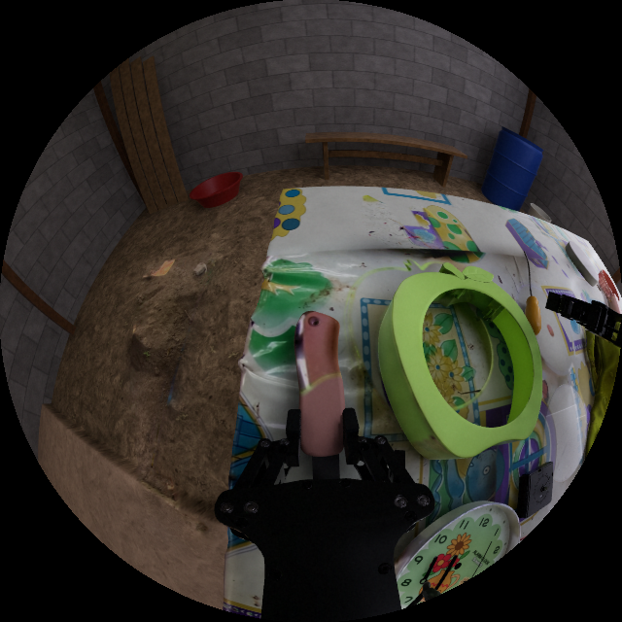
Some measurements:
distance between the pink handled knife at (x=315, y=378) and the point at (x=530, y=372): 200 mm.
the pink handled knife at (x=315, y=378) depth estimate: 133 mm.
the point at (x=482, y=371) range from camera: 152 mm.
the orange handled screwdriver at (x=535, y=318) z distance from camera: 150 mm.
the point at (x=337, y=450) camera depth: 108 mm.
